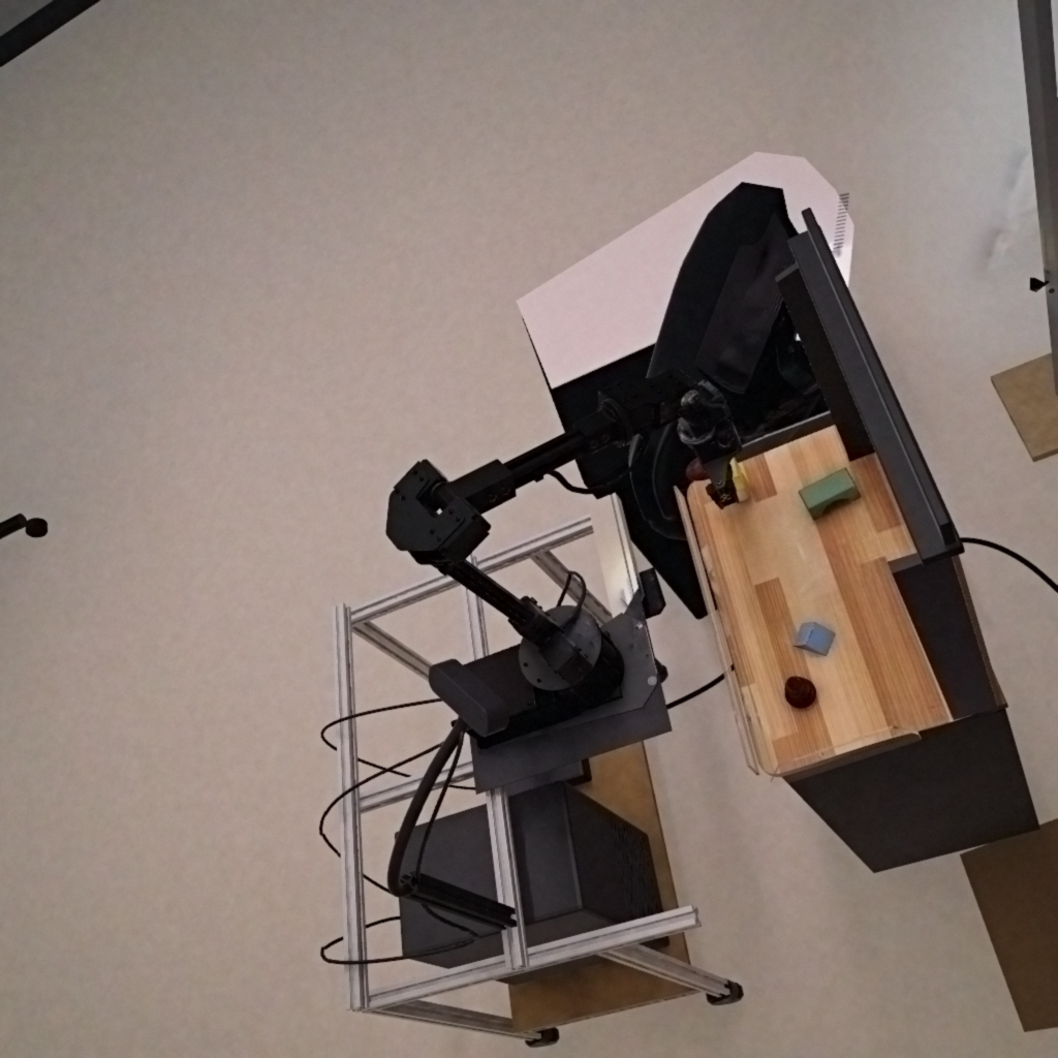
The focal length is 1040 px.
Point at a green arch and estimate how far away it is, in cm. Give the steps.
Pixel: (841, 489)
Edge pixels: (805, 506), (854, 481)
Apparent size = sqrt((854 - 805)^2 + (506 - 481)^2) = 55 px
Real size ≈ 6.1 cm
Distance = focal length * real size / apparent size = 1040 * 6.1 / 55 = 115.3 cm
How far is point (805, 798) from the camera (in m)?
1.19
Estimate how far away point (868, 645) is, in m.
1.13
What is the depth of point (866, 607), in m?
1.15
